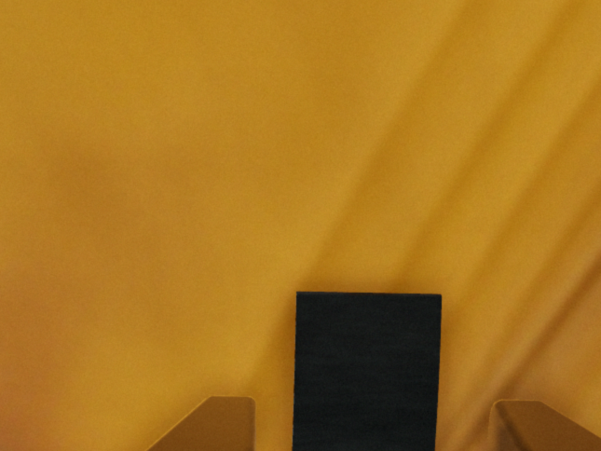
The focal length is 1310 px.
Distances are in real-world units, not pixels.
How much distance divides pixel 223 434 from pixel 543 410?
27 mm

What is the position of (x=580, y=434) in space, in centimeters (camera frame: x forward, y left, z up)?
(10.0, -2.1, -1.6)

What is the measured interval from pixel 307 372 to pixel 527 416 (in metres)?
0.020

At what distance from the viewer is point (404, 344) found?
113 mm

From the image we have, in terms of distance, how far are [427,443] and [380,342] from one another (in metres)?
0.010

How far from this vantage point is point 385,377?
0.113 m

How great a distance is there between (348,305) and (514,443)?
2.0 centimetres

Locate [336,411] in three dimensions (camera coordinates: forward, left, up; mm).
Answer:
(114, -3, -16)

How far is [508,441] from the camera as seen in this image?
0.102 meters

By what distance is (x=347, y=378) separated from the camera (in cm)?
11.3

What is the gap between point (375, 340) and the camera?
0.369 feet

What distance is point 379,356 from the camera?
113mm

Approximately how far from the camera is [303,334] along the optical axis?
0.368ft

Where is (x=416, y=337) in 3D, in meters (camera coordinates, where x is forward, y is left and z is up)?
(0.113, -0.010, -0.010)

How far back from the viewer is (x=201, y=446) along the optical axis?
0.095 meters

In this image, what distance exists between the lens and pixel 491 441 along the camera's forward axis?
10.9 cm
